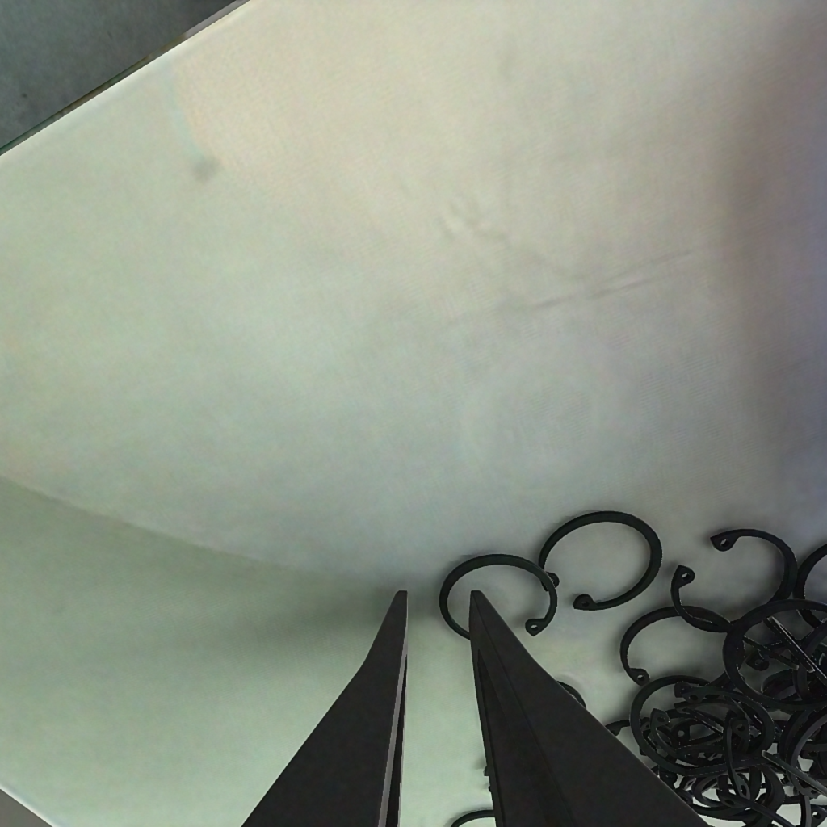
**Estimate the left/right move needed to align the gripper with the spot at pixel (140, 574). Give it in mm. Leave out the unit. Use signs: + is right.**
-94

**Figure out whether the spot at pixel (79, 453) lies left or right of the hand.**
left

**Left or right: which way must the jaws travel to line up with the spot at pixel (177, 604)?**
left

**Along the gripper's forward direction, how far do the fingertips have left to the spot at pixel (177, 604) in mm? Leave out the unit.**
5

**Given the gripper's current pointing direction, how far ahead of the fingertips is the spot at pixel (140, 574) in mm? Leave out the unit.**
5

